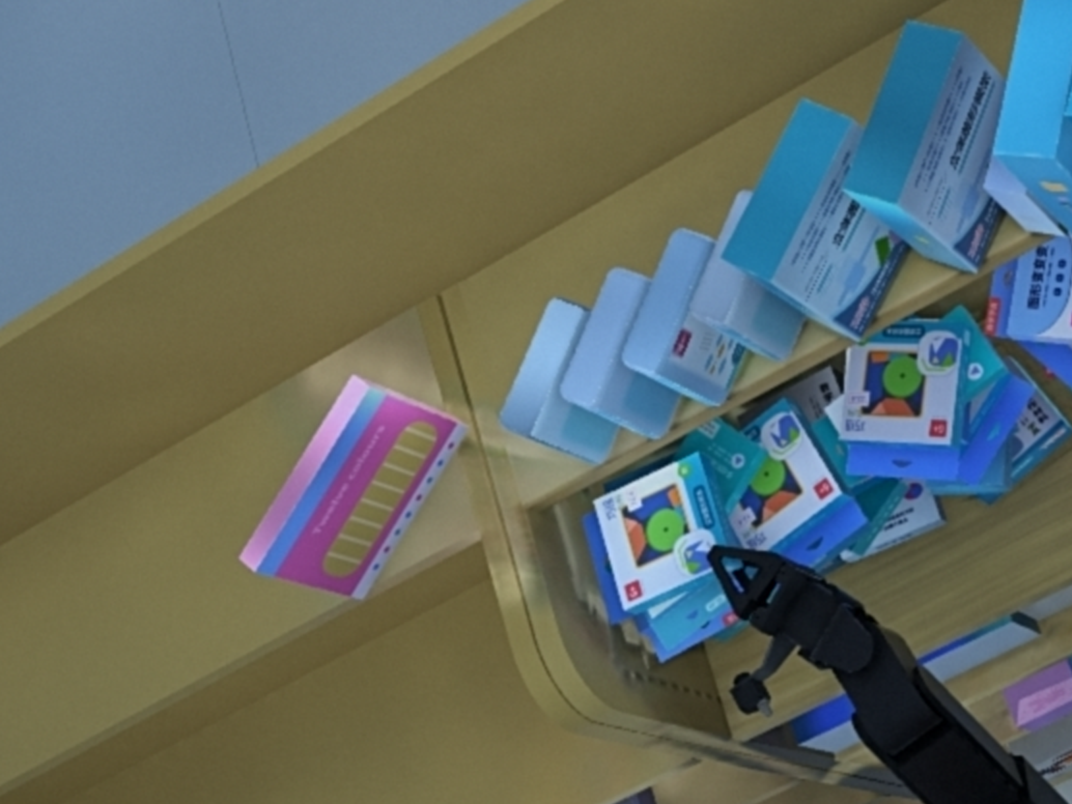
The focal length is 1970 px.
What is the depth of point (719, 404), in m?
1.835
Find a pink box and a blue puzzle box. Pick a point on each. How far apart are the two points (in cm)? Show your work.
Pink box: pixel (304, 530), depth ≈ 184.5 cm
Blue puzzle box: pixel (651, 571), depth ≈ 187.0 cm
Gap across the image ≈ 32.7 cm
Depth gap = 187.0 − 184.5 = 2.5 cm
Straight-line distance = √(gap across the image² + depth gap²) = √(32.7² + 2.5²) = 32.8 cm
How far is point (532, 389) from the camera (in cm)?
177.7
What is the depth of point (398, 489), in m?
1.925
